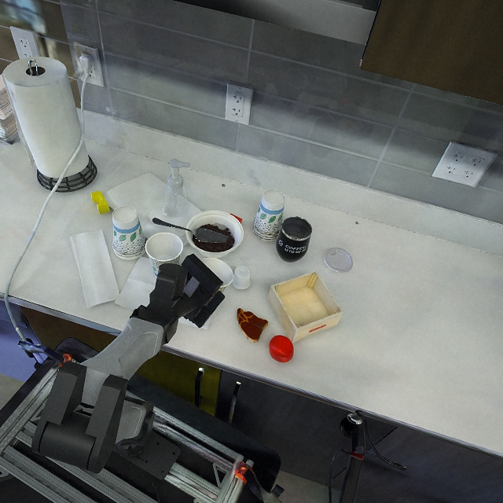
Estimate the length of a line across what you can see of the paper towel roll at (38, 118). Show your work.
Actual span ≈ 17.0 cm
Opposite edges: (16, 125), (76, 107)
Apparent span = √((76 − 16)² + (125 − 107)²) = 63 px
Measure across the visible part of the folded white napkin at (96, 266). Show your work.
Actual span ≈ 8.0 cm
Opposite edges: (79, 271), (111, 263)
Apparent span = √((111 − 79)² + (271 − 263)²) = 33 px
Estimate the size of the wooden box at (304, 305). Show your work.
Actual span ≈ 14.7 cm
Opposite edges: (291, 278), (318, 332)
Apparent span = √((318 − 291)² + (332 − 278)²) = 60 px
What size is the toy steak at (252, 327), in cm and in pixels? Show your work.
Actual span ≈ 6.7 cm
Opposite edges: (237, 319), (261, 332)
Apparent span = √((261 − 237)² + (332 − 319)²) = 27 px
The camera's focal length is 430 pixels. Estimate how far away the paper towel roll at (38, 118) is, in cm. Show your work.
Depth = focal length × actual span / apparent span = 430 × 17.0 / 63 = 116.0 cm
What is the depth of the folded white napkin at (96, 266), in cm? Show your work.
Depth = focal length × actual span / apparent span = 430 × 8.0 / 33 = 104.2 cm
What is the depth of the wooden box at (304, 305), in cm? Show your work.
Depth = focal length × actual span / apparent span = 430 × 14.7 / 60 = 105.3 cm
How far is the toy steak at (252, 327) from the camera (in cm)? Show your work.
Depth = focal length × actual span / apparent span = 430 × 6.7 / 27 = 106.7 cm
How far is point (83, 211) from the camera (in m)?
1.214
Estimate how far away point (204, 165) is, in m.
1.357
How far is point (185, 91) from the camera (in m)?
1.187
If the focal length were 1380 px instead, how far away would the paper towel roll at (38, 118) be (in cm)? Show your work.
Depth = focal length × actual span / apparent span = 1380 × 17.0 / 63 = 372.4 cm
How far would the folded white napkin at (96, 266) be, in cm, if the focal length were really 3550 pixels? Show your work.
Depth = focal length × actual span / apparent span = 3550 × 8.0 / 33 = 860.6 cm
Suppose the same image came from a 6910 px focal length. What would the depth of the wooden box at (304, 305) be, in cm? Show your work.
Depth = focal length × actual span / apparent span = 6910 × 14.7 / 60 = 1693.0 cm
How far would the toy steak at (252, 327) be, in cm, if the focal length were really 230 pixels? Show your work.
Depth = focal length × actual span / apparent span = 230 × 6.7 / 27 = 57.1 cm
